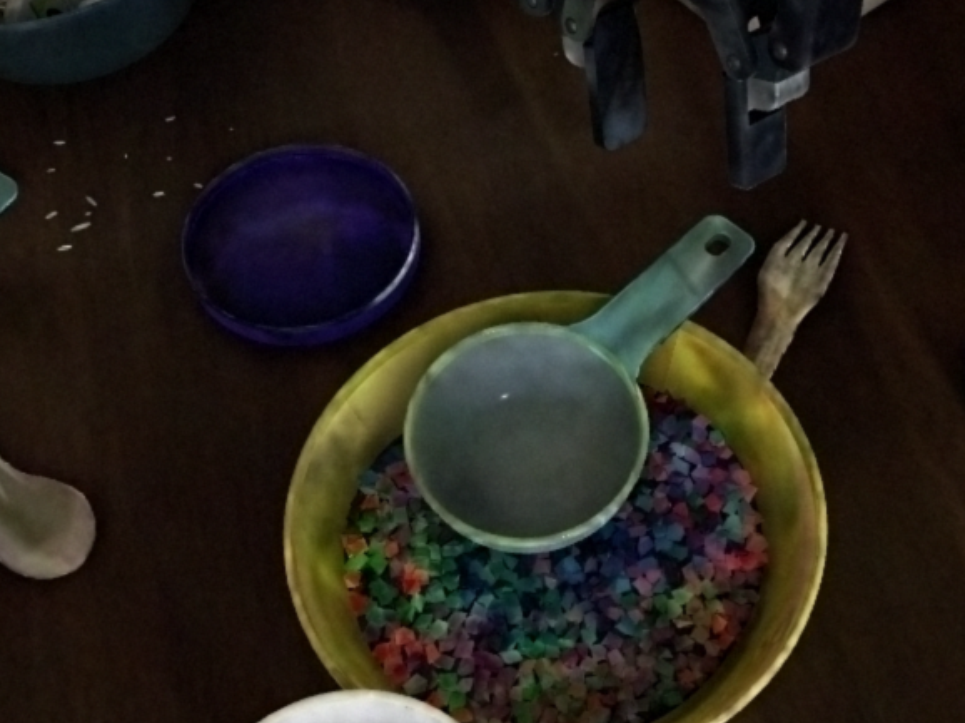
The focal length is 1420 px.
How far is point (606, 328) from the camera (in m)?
0.493
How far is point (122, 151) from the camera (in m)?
0.651
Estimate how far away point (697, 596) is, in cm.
47.8
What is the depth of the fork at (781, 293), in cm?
58.2
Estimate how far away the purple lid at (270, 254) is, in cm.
60.5
